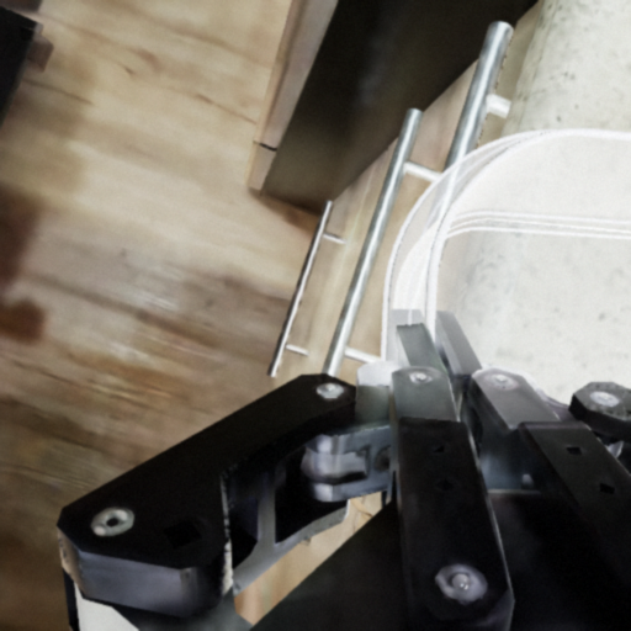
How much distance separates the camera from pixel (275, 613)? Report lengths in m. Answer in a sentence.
In this image, the depth of pixel (275, 613) is roughly 0.079 m.
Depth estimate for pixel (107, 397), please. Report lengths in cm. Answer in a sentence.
In this image, the depth of pixel (107, 397) is roughly 102.6 cm.
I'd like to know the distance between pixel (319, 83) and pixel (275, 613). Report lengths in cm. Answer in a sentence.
Going straight from pixel (319, 83) to pixel (275, 613) covers 55.9 cm.
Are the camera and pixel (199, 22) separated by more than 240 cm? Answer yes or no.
no
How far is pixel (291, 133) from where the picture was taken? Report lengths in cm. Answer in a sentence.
The distance between the lens and pixel (291, 133) is 73.4 cm.
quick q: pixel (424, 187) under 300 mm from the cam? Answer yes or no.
no
